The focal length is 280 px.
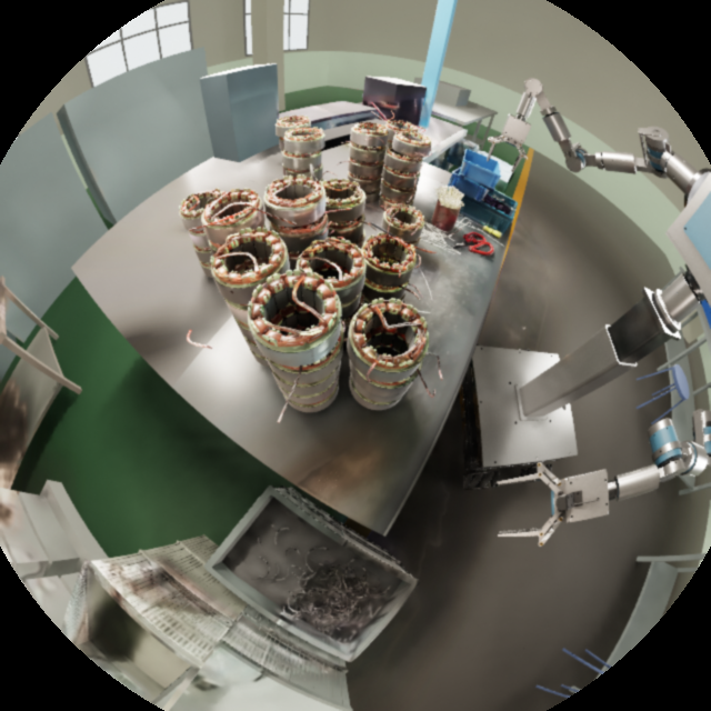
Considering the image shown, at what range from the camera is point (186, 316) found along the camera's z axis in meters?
0.638

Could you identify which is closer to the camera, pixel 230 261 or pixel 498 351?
pixel 230 261

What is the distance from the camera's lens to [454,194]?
0.797 meters

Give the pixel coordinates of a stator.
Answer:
(386, 314)

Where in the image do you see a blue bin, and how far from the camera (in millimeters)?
(470, 168), 749 millimeters

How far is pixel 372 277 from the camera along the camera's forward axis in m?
0.556

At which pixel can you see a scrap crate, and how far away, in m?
(297, 540), 0.760 m

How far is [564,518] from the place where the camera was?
1.062ft

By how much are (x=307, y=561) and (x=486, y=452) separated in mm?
786

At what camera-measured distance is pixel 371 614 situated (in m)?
0.649

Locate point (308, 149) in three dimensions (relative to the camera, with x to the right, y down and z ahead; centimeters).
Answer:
(-13.3, -58.0, 62.6)

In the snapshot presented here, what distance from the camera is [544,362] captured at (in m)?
1.206

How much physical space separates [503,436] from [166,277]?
137.9 centimetres

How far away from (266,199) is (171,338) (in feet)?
1.391

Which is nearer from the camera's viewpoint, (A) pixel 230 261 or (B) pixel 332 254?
(A) pixel 230 261

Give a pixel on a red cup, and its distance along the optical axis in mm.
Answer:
[444,213], 809 mm

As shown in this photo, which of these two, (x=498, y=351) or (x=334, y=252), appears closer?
(x=334, y=252)

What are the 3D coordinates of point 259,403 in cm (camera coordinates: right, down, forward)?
(-20.2, 10.2, 55.6)

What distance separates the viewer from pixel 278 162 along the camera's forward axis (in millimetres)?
1044

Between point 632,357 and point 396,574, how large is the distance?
3.240 ft

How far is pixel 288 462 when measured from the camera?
1.666ft
